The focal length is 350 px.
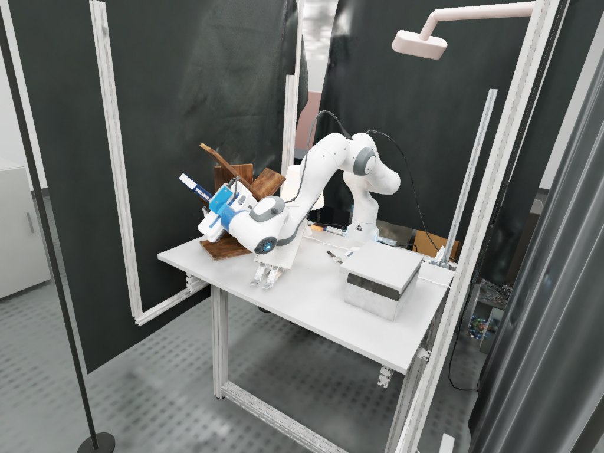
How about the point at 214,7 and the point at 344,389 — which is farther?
the point at 344,389

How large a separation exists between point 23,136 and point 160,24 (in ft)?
1.864

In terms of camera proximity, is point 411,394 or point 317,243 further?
point 317,243

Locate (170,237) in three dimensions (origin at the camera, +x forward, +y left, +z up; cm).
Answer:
(146.2, 55.4, -4.6)

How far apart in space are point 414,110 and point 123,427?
2.205m

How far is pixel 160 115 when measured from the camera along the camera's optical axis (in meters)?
1.264

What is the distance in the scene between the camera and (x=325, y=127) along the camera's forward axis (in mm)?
2372

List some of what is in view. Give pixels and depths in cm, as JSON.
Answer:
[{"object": "blue book", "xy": [182, 177], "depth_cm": 118.4}, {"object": "grey box", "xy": [389, 281], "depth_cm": 98.8}]

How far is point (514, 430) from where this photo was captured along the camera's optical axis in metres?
0.765

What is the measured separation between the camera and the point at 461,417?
1731 mm

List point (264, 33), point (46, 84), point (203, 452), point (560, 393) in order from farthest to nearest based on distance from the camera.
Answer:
point (264, 33) > point (203, 452) > point (46, 84) > point (560, 393)

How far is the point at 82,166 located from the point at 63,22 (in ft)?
1.287

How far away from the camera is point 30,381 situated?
1.720m

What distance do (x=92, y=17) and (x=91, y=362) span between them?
3.757 ft

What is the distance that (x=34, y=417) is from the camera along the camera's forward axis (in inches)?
60.97

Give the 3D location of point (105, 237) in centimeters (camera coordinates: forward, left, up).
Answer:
(120.9, 68.4, -3.8)

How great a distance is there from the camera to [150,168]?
4.215 feet

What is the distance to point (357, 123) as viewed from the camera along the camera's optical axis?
7.326 ft
